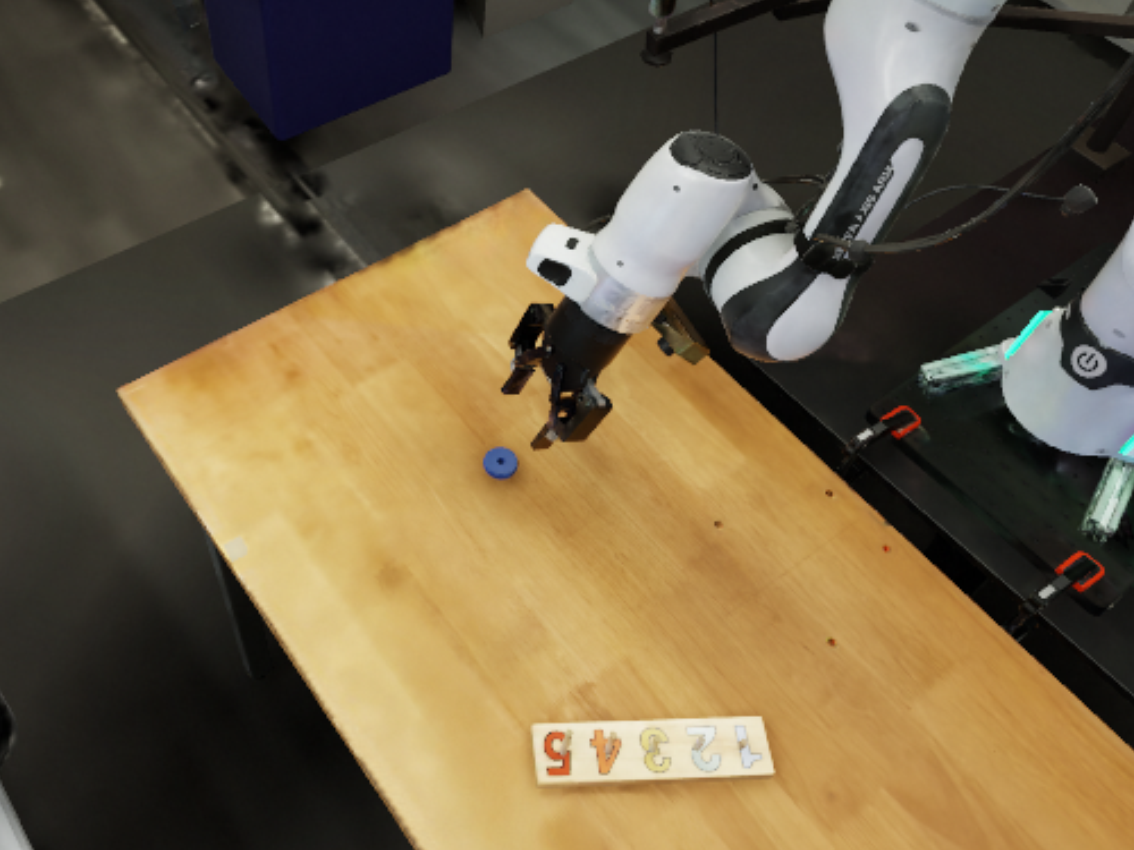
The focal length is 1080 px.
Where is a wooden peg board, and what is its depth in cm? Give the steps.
Pixel: (731, 760)
Edge pixels: (533, 756), (768, 747)
Size in the image = sqrt((768 - 533)^2 + (756 - 747)^2) = 235 px
Real size: about 21.6 cm
Distance from the camera = focal length * real size / size in the image = 1080 * 21.6 / 235 = 99.3 cm
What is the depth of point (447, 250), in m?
1.37
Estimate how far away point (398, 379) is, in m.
1.25
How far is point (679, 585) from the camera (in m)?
1.10
